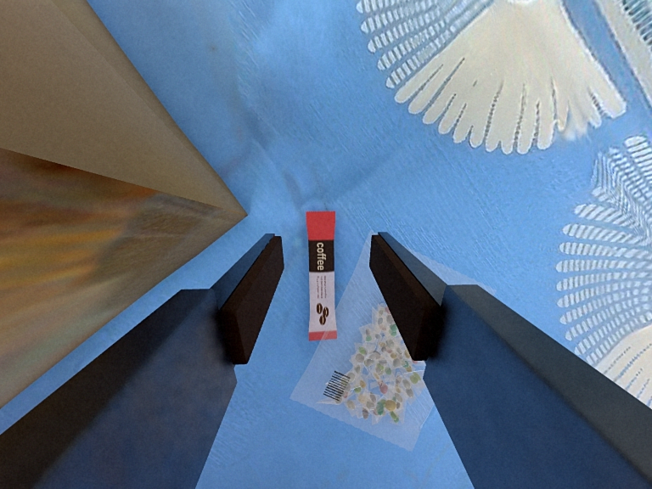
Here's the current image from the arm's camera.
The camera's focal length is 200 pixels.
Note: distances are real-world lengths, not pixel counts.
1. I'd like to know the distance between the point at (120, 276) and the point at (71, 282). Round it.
About 2 cm.
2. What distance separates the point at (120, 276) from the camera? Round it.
It's about 10 cm away.
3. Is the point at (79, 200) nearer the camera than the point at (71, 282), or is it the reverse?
The point at (79, 200), I think.
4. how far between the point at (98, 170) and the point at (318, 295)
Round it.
Somewhere around 13 cm.
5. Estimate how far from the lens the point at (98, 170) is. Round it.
It's 5 cm away.
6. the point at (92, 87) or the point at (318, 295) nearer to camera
Should be the point at (92, 87).
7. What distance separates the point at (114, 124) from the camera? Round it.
Around 7 cm.
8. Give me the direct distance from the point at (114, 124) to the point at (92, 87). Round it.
approx 2 cm
